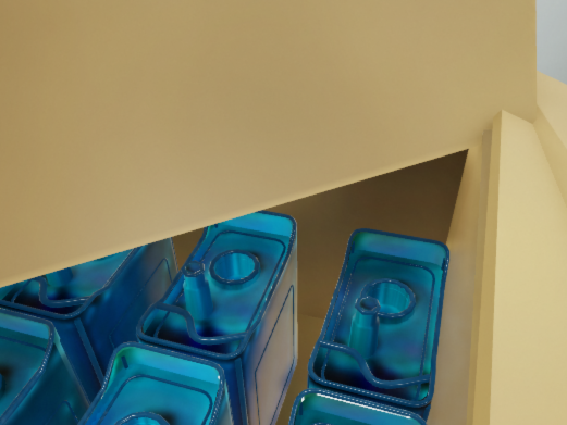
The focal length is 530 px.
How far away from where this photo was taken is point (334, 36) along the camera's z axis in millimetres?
226

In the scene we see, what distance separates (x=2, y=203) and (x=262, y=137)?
0.097 meters

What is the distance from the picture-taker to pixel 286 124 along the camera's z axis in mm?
205

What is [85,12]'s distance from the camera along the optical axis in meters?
0.234

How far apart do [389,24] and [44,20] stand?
0.147 m

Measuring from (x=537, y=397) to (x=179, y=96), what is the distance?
0.534ft

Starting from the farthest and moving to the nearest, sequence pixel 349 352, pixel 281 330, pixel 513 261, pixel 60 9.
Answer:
pixel 281 330 > pixel 60 9 > pixel 349 352 > pixel 513 261

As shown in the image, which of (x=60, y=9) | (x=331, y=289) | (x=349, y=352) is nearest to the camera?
(x=349, y=352)

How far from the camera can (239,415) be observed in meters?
0.234

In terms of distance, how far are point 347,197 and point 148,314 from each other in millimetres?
135

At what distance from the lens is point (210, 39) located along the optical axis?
0.226 meters

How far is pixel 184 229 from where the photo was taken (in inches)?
7.25

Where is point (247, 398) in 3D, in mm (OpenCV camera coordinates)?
(-16, 83, 231)

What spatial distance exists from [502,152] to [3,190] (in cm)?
17.6

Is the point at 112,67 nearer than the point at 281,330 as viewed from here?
Yes

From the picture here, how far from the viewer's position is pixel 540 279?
0.138m

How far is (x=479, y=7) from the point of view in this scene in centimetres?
22.6

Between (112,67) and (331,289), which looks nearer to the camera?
(112,67)

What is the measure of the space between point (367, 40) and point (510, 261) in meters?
0.121

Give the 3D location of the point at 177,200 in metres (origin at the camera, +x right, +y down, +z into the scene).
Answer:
(-0.038, -0.004, 0.190)

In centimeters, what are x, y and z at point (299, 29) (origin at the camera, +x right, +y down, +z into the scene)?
(0.7, -7.6, 22.8)

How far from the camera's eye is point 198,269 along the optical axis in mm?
224
